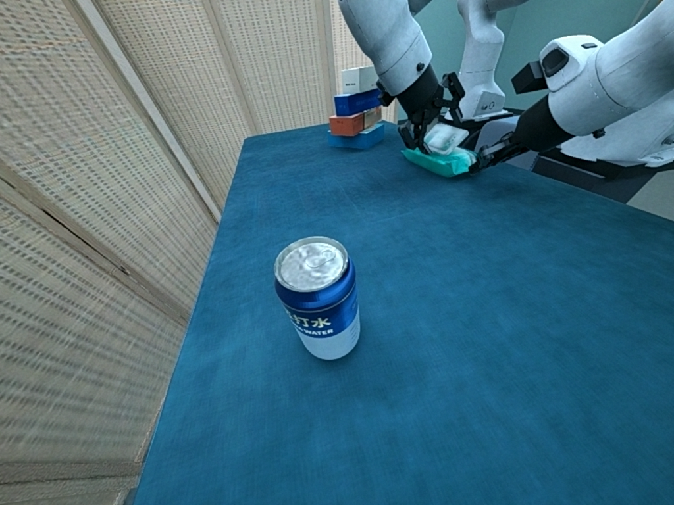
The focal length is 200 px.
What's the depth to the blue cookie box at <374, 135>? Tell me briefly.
That's 27.5 inches.
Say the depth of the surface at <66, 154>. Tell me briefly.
Close to 22.5 inches.
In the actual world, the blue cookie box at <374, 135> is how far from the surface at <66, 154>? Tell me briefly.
The distance is about 36.6 inches.
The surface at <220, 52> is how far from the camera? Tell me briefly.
The surface at <220, 52> sits about 41.3 inches away.
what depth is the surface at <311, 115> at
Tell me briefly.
I'd say 52.5 inches.
